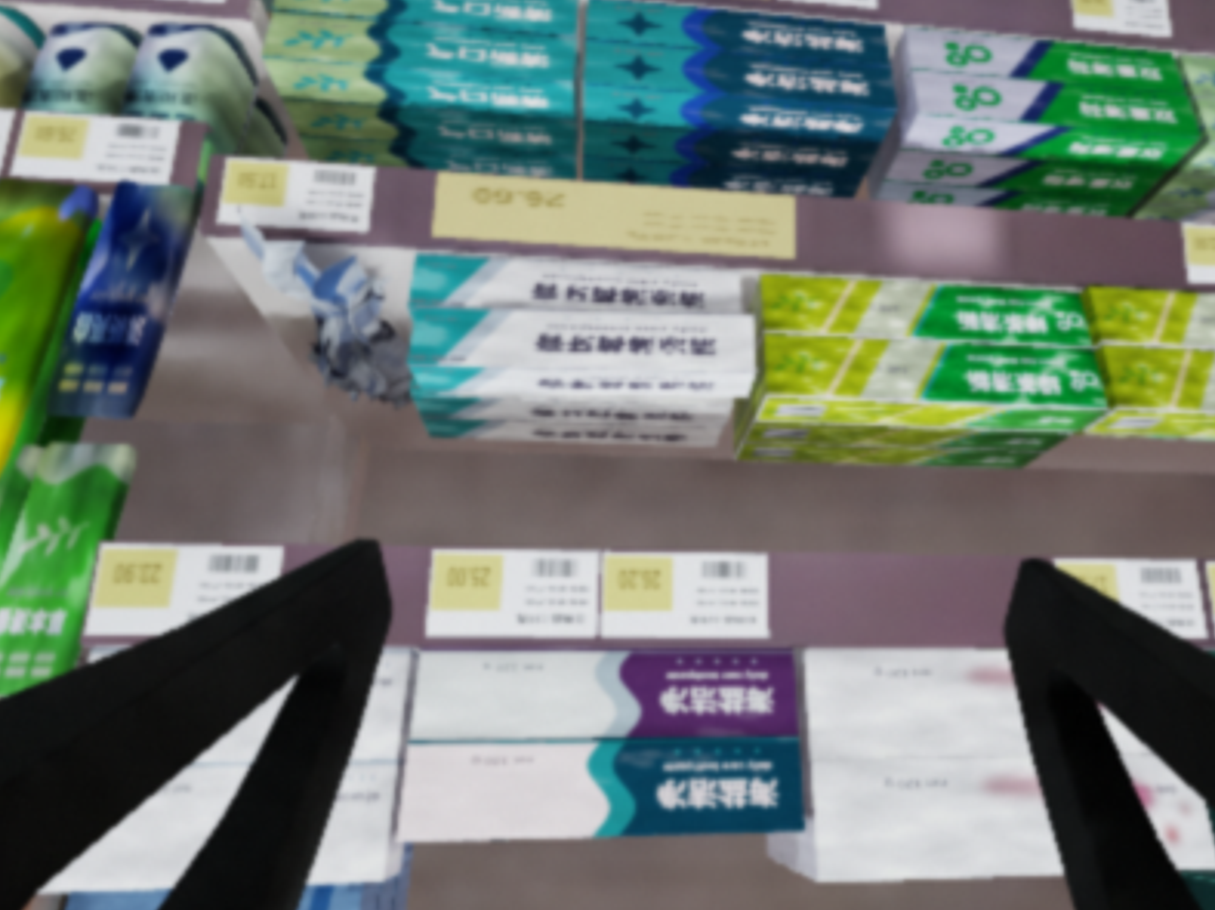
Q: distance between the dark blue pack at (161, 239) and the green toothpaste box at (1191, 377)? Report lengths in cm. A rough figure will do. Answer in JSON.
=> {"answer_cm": 65}
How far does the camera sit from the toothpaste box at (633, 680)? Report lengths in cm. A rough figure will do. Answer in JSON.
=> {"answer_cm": 41}
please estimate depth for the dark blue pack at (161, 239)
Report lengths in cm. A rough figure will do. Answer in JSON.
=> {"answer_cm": 47}
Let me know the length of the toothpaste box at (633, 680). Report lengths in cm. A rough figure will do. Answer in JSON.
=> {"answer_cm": 19}
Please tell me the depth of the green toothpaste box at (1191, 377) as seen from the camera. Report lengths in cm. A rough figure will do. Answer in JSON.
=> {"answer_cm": 53}
